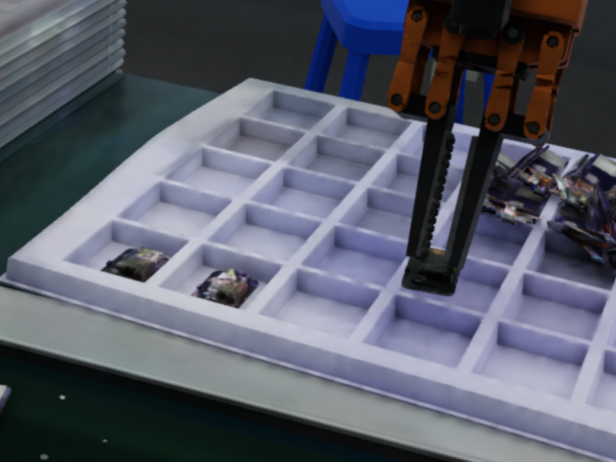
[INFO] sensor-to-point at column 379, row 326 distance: 69.7 cm.
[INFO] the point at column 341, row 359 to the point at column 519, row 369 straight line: 9.3 cm.
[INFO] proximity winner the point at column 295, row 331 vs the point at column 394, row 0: The point at column 295, row 331.
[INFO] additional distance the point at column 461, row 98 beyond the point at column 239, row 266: 177.1 cm.
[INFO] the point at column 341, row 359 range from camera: 66.0 cm.
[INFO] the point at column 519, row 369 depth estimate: 68.8 cm.
